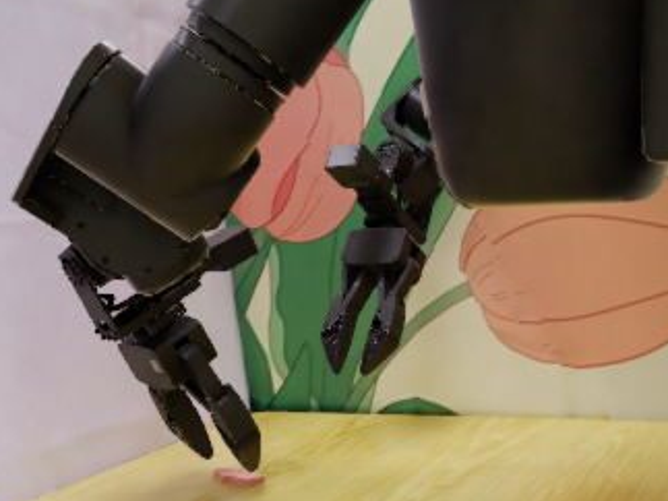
<question>Which one is more in the foreground, the point at column 571, row 164 or the point at column 385, row 303?</question>
<answer>the point at column 571, row 164</answer>
<question>Which one is more in the foreground, the point at column 588, row 497 or the point at column 611, row 5?</question>
<answer>the point at column 611, row 5</answer>
<question>Distance of the point at column 48, row 212 from the lens in mm?</question>
<answer>774 mm</answer>
